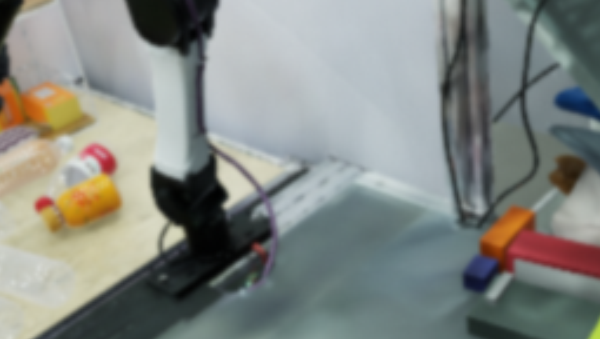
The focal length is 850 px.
[request] Give me the depth of the dark grey rectangular slab near column 514, row 321. Use m.
[reply] Roughly 0.95 metres from the viewpoint.
[request] What distance separates the spot at column 372, row 100 from the dark grey rectangular slab near column 514, row 321? Use m.
[reply] Approximately 0.44 metres.
[request] From where this photo was taken, how far away is the spot at column 132, row 297? Use m.
[reply] Its depth is about 1.16 metres.
[request] How far back is the spot at column 31, row 34 relative to the spot at column 384, row 154, as seen by the camera? Use m.
[reply] Roughly 0.46 metres farther from the camera.
[request] What is the distance between the camera and the spot at column 314, row 12? Use m.
[reply] It's 1.27 metres away.
[request] Where along the depth axis is the spot at column 372, row 100, counting from the camera? Use m.
[reply] 1.27 metres, roughly.
[request] How far is the spot at column 521, row 36 away from the spot at column 132, row 297? Use m.
[reply] Somewhere around 0.75 metres.
